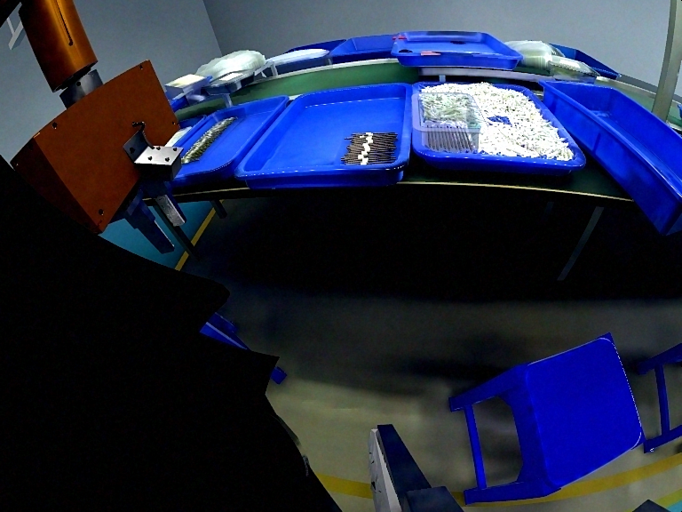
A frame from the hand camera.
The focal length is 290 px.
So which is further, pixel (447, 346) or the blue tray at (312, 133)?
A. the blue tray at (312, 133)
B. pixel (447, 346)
B

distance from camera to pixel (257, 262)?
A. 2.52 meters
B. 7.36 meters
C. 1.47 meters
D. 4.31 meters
C

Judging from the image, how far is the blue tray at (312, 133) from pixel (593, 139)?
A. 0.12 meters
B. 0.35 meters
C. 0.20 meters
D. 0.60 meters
D

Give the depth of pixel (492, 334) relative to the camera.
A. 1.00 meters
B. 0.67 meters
A

